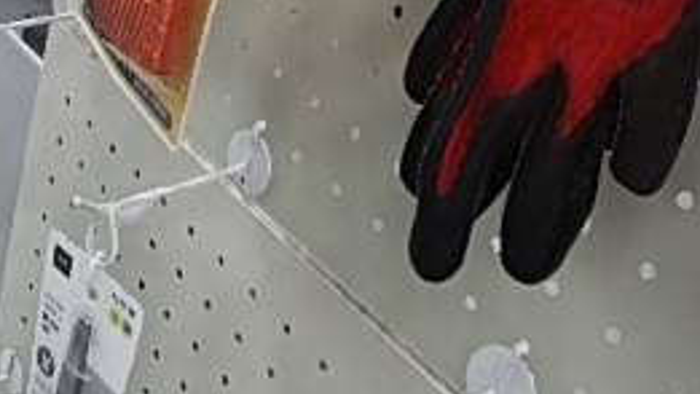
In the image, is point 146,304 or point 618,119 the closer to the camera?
point 618,119

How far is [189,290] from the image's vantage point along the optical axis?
1.941 ft

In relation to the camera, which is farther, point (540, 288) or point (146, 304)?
point (146, 304)

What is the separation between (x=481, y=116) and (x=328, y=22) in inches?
7.10

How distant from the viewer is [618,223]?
0.393m

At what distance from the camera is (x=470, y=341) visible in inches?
17.72

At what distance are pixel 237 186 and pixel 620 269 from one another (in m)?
0.216

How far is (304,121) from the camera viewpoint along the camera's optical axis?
506mm

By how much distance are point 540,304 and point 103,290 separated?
200 millimetres

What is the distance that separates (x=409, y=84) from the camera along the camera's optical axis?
365 mm

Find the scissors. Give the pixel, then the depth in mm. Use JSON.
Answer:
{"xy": [89, 357], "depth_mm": 514}

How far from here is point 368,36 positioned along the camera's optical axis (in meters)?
0.469

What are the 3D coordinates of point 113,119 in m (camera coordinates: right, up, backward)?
(-0.138, 0.045, -0.629)

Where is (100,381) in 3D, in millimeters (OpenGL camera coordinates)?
(-119, -88, -511)

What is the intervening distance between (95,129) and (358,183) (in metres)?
0.226

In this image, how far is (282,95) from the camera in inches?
20.27

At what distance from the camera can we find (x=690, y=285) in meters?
0.377

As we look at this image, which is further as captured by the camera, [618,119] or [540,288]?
[540,288]
